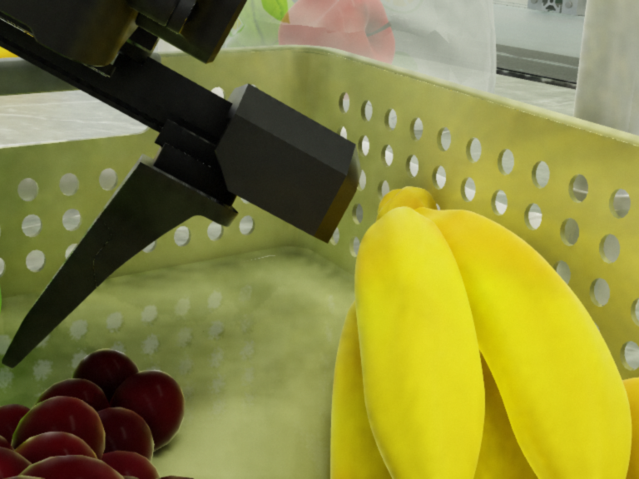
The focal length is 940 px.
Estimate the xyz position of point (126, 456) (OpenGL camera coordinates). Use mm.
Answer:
(-42, -48, -206)

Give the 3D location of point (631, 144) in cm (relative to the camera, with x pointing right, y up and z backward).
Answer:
(8.0, 2.4, -23.9)

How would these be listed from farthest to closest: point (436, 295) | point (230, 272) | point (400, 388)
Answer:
1. point (230, 272)
2. point (436, 295)
3. point (400, 388)

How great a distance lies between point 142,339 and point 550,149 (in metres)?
0.14

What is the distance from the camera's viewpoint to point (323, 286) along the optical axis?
1.136 feet

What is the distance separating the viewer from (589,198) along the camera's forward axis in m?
0.25

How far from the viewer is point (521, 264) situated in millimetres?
218

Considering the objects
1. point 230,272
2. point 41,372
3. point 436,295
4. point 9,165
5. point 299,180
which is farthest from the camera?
point 230,272

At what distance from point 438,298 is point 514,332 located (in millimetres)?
18

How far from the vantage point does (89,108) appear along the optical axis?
60.7 centimetres

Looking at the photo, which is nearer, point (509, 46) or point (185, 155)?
point (185, 155)

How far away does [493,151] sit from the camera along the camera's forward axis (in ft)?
0.92

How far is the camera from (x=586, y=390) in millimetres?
170

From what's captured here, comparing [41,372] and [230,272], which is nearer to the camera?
[41,372]

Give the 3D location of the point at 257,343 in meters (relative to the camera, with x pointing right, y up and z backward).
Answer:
(-0.020, -0.033, -0.300)

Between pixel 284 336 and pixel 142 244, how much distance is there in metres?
0.07

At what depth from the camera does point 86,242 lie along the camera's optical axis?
0.832ft

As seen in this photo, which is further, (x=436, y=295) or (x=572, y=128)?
(x=572, y=128)

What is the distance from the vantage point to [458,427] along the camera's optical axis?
16.6cm

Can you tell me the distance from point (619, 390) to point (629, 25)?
141mm

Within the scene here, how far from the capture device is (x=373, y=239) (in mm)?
244

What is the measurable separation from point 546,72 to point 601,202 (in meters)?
0.57

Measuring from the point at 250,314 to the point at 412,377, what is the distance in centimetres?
15.1
